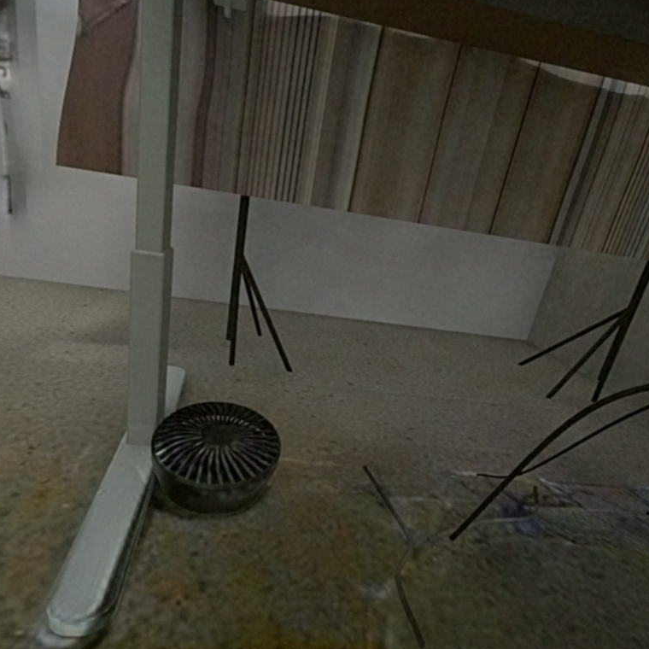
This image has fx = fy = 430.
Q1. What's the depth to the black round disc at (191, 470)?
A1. approximately 24.7 in

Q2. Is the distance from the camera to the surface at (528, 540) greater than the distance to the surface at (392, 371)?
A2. no

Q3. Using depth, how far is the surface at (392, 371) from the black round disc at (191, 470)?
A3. approximately 32.3 in

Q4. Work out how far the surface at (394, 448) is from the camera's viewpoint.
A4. approximately 35.6 in

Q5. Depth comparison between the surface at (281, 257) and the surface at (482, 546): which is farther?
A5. the surface at (281, 257)

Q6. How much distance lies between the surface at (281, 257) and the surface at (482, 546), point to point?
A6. approximately 51.4 in

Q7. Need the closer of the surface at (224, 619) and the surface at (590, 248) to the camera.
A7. the surface at (224, 619)

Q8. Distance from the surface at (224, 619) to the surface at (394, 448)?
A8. approximately 20.1 in

